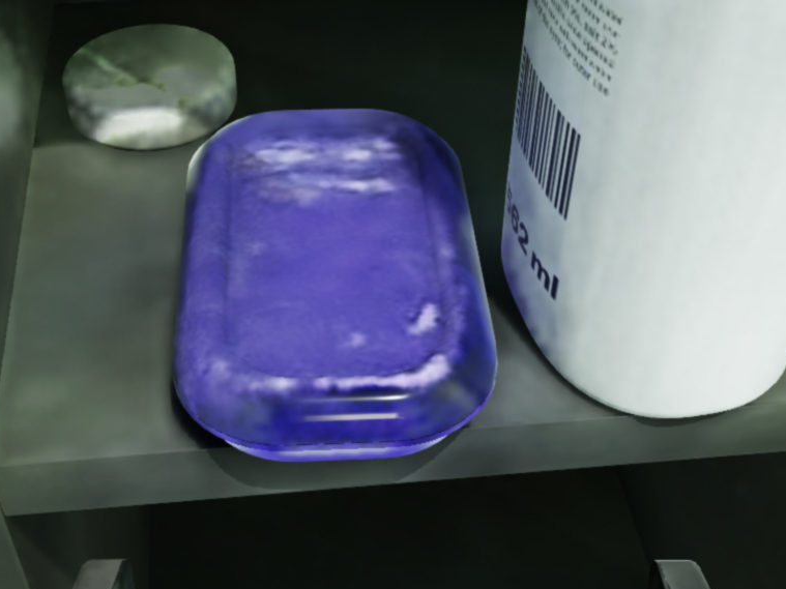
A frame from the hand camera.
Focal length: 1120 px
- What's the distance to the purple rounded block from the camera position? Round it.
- 0.23 meters
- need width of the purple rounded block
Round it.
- 0.07 meters
